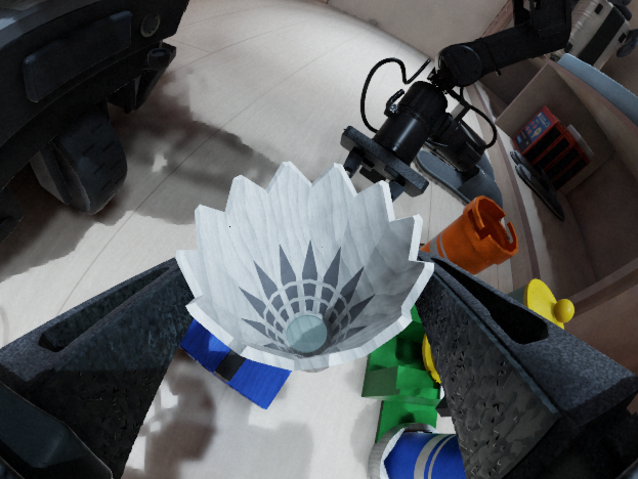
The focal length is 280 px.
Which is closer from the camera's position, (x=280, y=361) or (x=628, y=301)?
(x=280, y=361)

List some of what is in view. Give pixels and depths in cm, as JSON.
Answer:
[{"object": "shuttlecock", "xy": [266, 258], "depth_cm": 9.9}, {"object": "orange tube", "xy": [474, 250], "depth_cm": 27.7}, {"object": "black sandal", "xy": [518, 157], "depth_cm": 69.9}, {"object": "red box", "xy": [581, 160], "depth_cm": 66.1}]

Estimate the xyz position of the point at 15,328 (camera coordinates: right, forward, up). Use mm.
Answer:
(-327, 161, -96)

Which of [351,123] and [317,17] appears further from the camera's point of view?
[317,17]

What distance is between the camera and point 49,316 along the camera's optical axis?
0.621ft

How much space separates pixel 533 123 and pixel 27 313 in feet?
4.38

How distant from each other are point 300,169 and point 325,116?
184 mm

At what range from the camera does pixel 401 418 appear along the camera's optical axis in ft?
0.90

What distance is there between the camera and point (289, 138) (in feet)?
1.49

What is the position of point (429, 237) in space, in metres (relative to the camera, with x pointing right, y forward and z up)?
(0.192, 0.460, 0.002)

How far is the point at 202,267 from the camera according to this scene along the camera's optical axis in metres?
0.07

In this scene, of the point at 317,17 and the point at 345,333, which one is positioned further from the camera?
the point at 317,17

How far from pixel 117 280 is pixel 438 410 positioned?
33.1cm

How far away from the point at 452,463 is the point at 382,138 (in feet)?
1.10

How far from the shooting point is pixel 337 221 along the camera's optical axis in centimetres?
9.6

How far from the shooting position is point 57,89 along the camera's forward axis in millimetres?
115

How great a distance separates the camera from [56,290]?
0.675ft

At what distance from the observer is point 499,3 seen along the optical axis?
3.113 feet
